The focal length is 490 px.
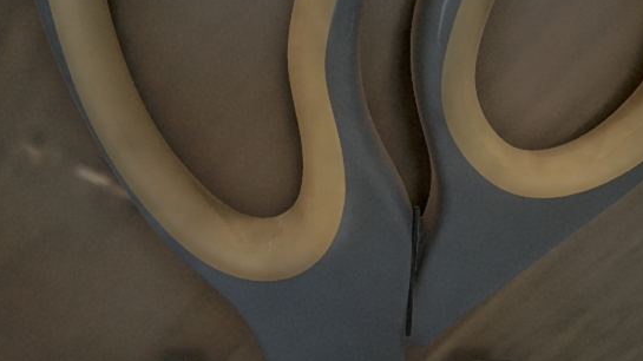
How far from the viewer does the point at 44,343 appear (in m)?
0.102

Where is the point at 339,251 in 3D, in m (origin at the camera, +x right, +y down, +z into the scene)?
(0.003, 0.010, 0.071)

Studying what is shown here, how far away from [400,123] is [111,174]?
0.047 meters

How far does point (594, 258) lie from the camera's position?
0.082 meters

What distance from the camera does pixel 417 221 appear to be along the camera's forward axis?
0.223ft

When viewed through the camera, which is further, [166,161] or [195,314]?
[195,314]

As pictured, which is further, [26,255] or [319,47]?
[26,255]

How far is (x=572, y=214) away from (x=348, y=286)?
0.034 metres

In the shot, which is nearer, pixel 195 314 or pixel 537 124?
pixel 537 124

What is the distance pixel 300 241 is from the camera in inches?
2.81

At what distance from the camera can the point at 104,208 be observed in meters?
0.086

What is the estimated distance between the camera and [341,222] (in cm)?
6.9

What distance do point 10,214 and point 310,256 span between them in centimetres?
5.4

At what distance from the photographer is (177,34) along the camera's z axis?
7.2 cm

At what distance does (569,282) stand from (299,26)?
0.215 ft

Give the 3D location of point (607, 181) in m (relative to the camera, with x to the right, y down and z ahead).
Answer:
(0.039, 0.000, 0.063)

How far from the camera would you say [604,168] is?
0.063 metres
